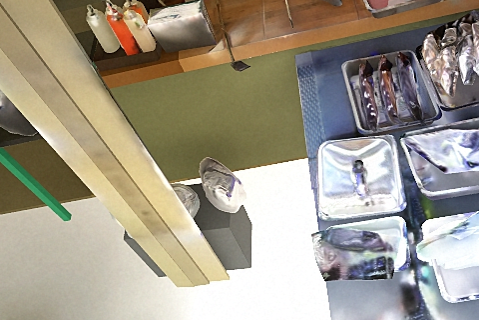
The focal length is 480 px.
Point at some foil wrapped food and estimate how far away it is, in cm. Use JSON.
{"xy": [447, 67], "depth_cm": 176.8}
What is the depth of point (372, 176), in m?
1.606
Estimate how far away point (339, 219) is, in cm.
159.7
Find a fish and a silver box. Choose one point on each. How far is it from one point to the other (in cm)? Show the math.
Fish: at (406, 70), depth ~ 183.8 cm
Silver box: at (196, 21), depth ~ 198.8 cm
Gap across the image ~ 87.2 cm
Depth gap = 198.8 - 183.8 = 15.0 cm
Total distance = sqrt(gap across the image**2 + depth gap**2) = sqrt(87.2**2 + 15.0**2) = 88.5 cm
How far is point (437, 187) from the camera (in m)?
1.590
